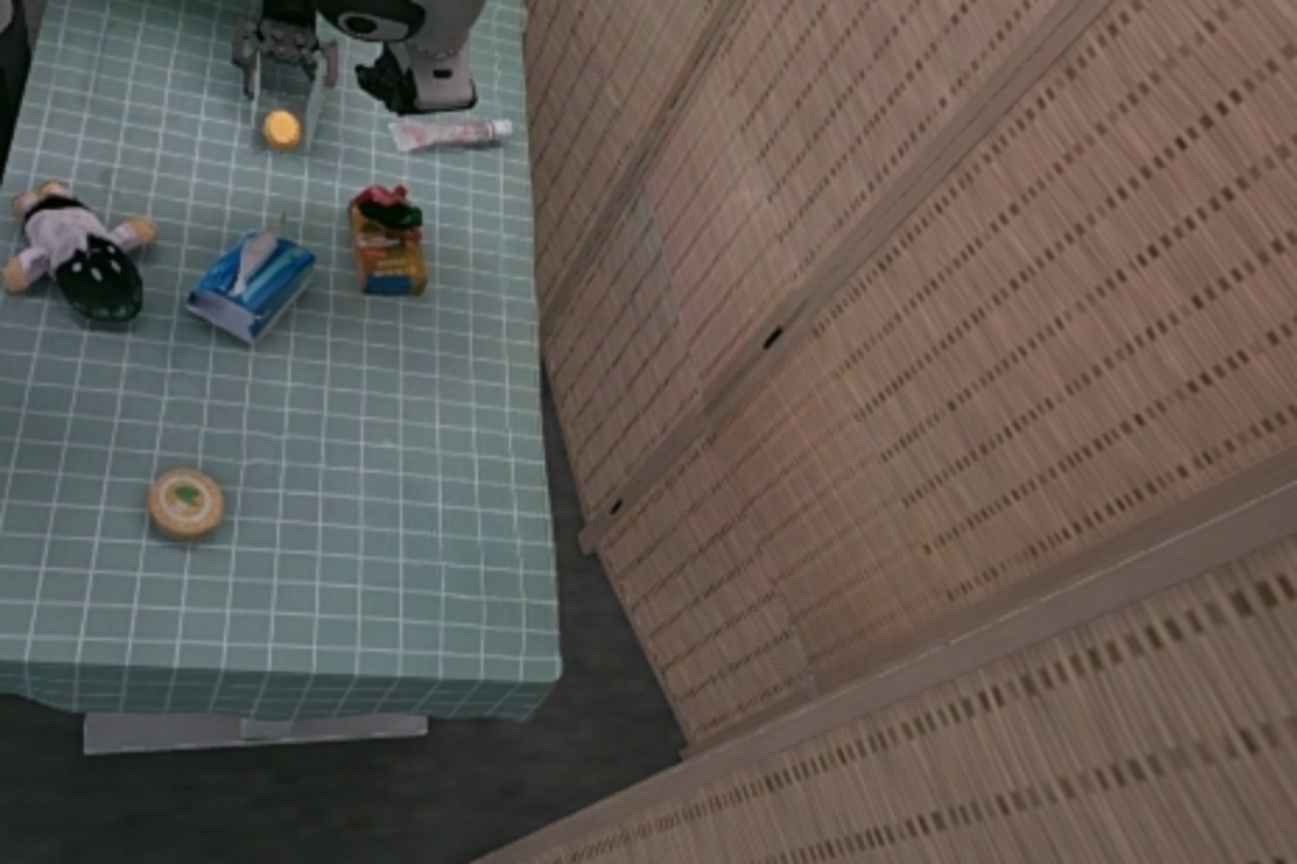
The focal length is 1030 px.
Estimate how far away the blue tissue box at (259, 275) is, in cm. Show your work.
Real span ~ 14.0 cm
Opposite edges: (218, 324), (289, 240)
Span in the image = sqrt((289 - 218)**2 + (324 - 240)**2) = 110 px
Depth = focal length * real span / span in the image = 1030 * 14.0 / 110 = 131.1 cm
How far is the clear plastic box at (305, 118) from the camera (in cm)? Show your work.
Real span ~ 13.6 cm
Opposite edges: (302, 156), (311, 53)
Span in the image = sqrt((311 - 302)**2 + (156 - 53)**2) = 103 px
Depth = focal length * real span / span in the image = 1030 * 13.6 / 103 = 136.0 cm
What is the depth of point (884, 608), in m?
1.474
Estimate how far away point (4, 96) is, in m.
1.397
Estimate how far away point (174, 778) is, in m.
1.713
